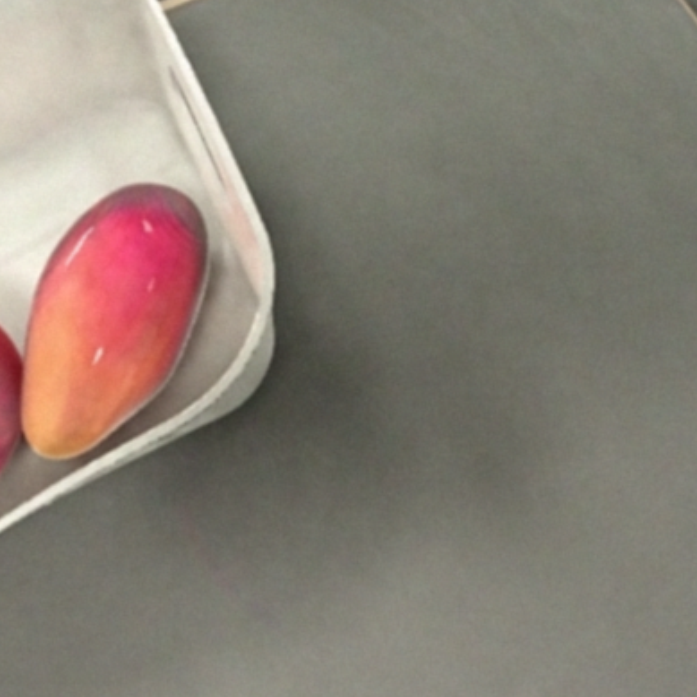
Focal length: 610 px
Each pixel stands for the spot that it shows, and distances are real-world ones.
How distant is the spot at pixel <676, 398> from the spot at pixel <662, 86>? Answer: about 7.2 inches
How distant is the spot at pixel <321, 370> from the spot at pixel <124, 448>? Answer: about 4.5 inches
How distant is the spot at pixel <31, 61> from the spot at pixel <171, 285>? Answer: about 5.6 inches
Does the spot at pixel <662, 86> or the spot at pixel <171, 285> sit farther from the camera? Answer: the spot at pixel <662, 86>
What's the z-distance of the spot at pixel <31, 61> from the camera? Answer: about 9.4 inches
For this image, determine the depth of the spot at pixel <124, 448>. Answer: about 6.3 inches
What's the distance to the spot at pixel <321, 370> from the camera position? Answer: about 10.3 inches
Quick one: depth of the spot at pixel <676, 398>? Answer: about 10.3 inches
